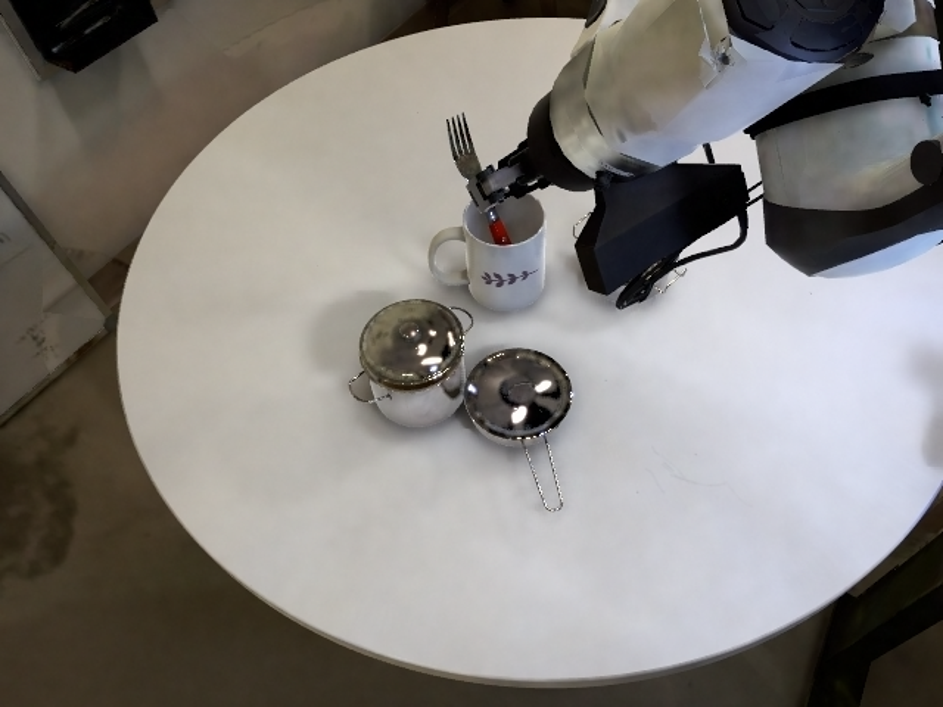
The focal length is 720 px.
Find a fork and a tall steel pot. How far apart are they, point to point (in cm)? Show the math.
Fork: at (467, 161), depth ≈ 71.0 cm
Tall steel pot: at (428, 402), depth ≈ 64.6 cm
Difference across the image ≈ 23.5 cm
Depth difference = 71.0 − 64.6 = 6.4 cm
Total distance = √(difference across the image² + depth difference²) = √(23.5² + 6.4²) = 24.4 cm
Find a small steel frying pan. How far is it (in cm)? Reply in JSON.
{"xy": [510, 442], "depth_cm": 65.3}
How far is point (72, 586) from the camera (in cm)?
137.4
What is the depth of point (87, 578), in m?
1.38
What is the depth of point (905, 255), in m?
0.38
